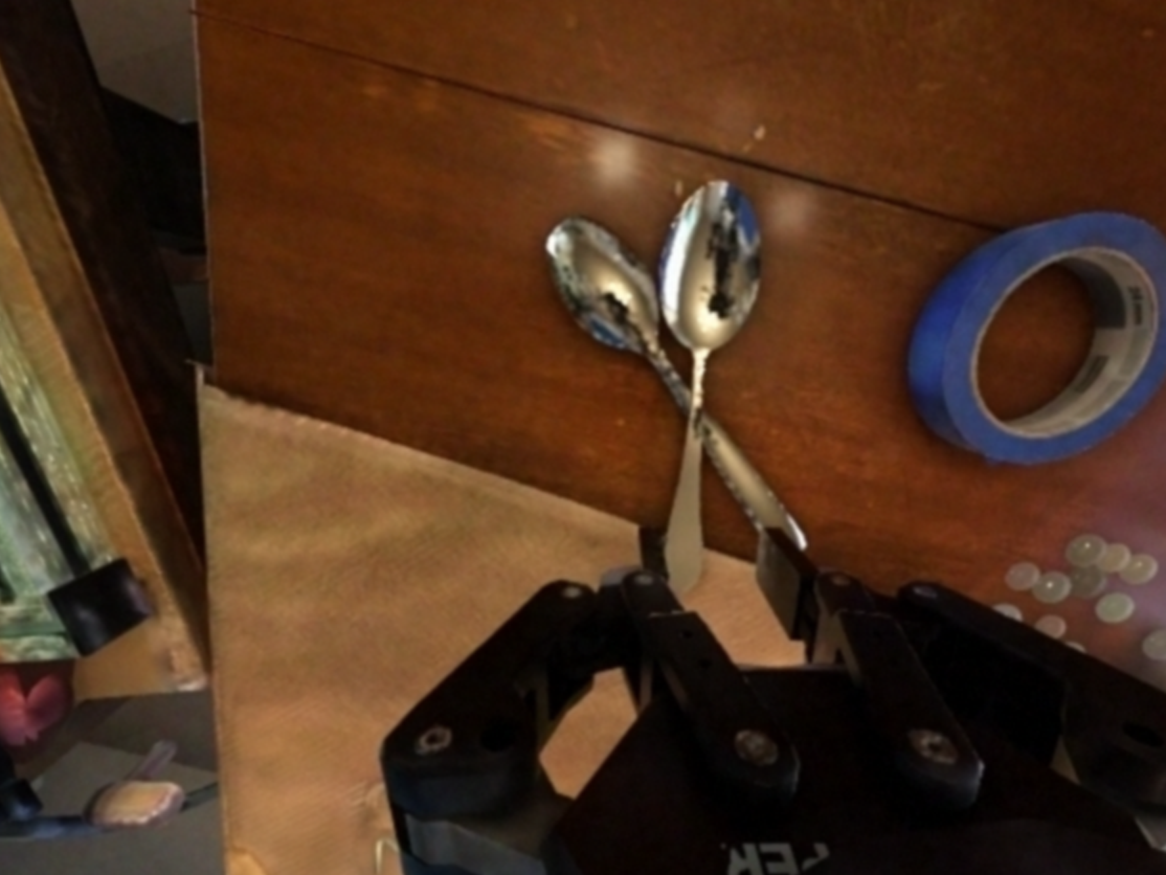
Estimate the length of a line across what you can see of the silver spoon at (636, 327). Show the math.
Physical span: about 9.8 cm
Opposite edges: (559, 224), (690, 399)
Span in pixels = sqrt((690 - 559)^2 + (399 - 224)^2) = 219 px
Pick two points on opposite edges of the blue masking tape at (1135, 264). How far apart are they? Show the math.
Physical span: about 10.8 cm
Opposite edges: (1021, 228), (1077, 452)
Span in pixels = sqrt((1077 - 1021)^2 + (452 - 228)^2) = 231 px
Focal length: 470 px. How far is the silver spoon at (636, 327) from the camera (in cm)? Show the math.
Distance from the camera = focal length * physical span / span in pixels = 470 * 9.8 / 219 = 21.0 cm
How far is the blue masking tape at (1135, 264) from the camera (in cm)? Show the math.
Distance from the camera = focal length * physical span / span in pixels = 470 * 10.8 / 231 = 22.0 cm
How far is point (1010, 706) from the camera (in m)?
0.101
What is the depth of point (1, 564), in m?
0.221
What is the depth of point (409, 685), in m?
0.292
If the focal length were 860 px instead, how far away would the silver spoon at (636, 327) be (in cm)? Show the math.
Distance from the camera = focal length * physical span / span in pixels = 860 * 9.8 / 219 = 38.5 cm
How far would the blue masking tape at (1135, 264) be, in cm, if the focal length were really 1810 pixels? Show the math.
Distance from the camera = focal length * physical span / span in pixels = 1810 * 10.8 / 231 = 84.6 cm
